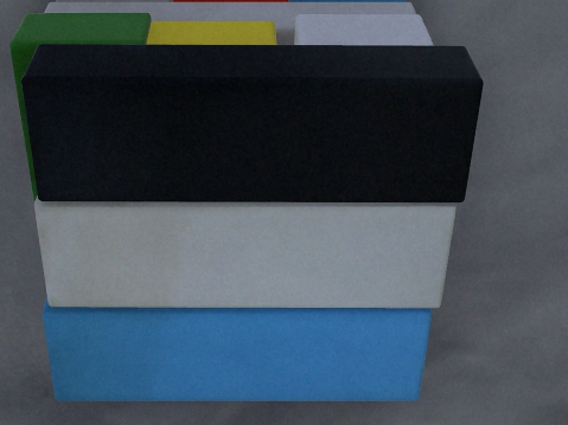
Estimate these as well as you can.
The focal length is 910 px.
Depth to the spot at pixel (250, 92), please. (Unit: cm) Roughly 10.0 centimeters
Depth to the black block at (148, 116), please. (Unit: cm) Roughly 10.1 centimeters
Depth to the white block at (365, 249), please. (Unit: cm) Roughly 11.3 centimeters
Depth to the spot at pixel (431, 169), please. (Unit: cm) Roughly 10.7 centimeters
